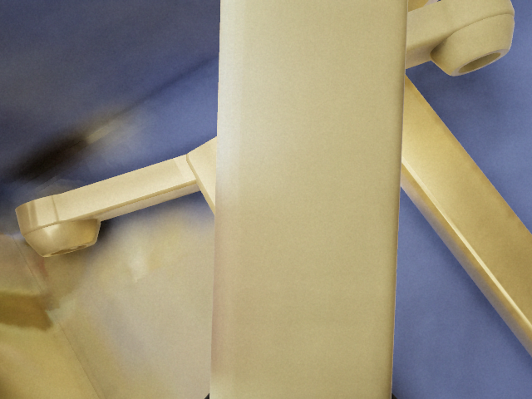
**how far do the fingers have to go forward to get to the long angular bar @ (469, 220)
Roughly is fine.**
12 cm or so.

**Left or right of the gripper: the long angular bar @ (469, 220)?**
I'm going with right.

